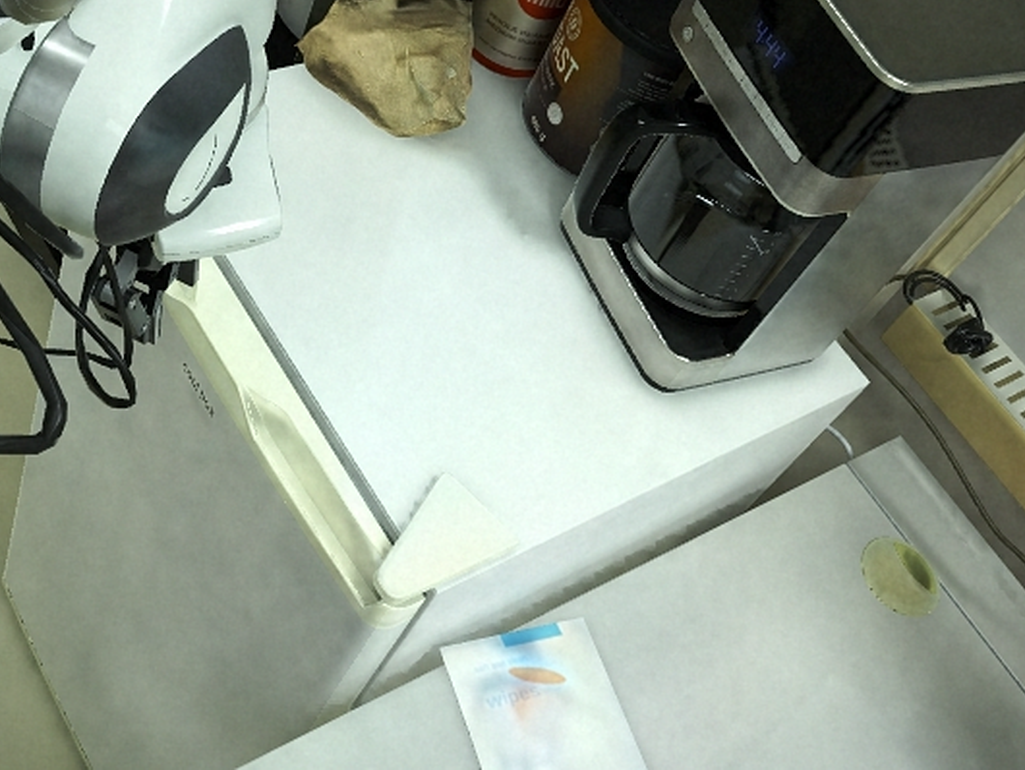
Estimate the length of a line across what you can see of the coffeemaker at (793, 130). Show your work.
Actual size ≈ 25.9 cm
Edges: (671, 18), (920, 246)
Size in pixels = √((920 − 671)² + (246 − 18)²) = 338 px
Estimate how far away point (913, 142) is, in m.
0.972
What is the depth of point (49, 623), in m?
1.659
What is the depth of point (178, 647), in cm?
132.8
